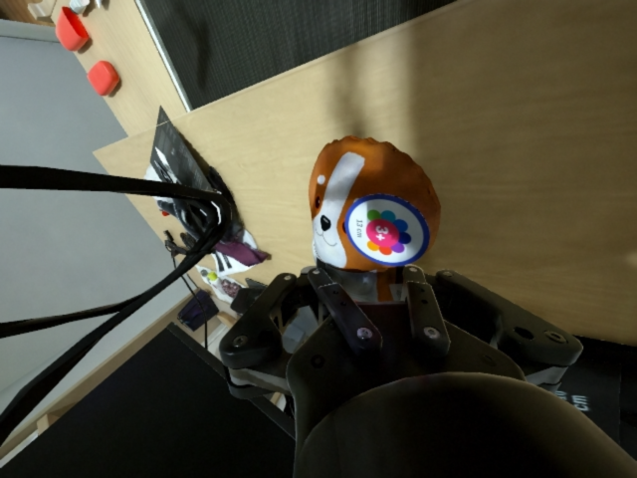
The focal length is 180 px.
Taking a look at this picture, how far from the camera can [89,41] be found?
38.2 centimetres

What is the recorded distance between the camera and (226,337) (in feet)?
0.24

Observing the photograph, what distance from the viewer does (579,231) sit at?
5.21 inches

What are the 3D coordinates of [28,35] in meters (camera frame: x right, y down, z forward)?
(-1.258, -0.883, 0.802)

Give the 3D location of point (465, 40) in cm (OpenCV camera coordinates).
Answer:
(8.8, -11.8, 11.0)

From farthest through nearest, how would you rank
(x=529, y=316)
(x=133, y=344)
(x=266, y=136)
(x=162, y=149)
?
(x=133, y=344) → (x=162, y=149) → (x=266, y=136) → (x=529, y=316)

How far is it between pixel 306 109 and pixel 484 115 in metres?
0.14

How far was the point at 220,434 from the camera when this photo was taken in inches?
11.49

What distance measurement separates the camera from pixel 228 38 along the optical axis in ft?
2.97

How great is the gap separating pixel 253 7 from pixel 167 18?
616mm

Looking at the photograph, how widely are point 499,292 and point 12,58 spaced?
1796mm

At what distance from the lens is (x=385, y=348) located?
0.233ft

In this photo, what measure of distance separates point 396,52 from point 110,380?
0.69 meters

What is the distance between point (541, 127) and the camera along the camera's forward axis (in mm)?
115

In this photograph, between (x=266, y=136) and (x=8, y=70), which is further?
(x=8, y=70)

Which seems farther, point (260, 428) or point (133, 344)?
point (133, 344)

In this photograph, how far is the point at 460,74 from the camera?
11.9 cm
